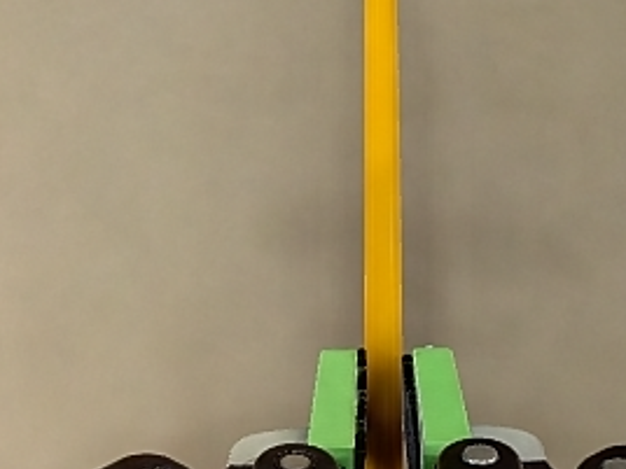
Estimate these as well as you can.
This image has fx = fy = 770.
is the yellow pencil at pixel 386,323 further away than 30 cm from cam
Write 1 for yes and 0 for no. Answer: 0
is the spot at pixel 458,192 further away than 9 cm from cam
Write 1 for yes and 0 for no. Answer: 1
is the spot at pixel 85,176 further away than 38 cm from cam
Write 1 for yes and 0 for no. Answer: 0
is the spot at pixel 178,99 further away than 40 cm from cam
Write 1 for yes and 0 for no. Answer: 0
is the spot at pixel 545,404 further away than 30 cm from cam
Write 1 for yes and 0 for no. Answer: 0
